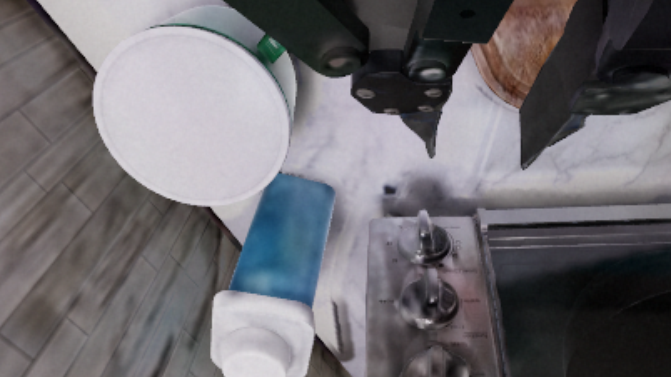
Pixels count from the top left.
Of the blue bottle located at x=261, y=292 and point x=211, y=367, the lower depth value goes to the blue bottle located at x=261, y=292.
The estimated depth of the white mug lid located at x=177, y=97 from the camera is 31 cm.
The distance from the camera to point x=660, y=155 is 39 cm.
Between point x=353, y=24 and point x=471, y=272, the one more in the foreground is point x=353, y=24.
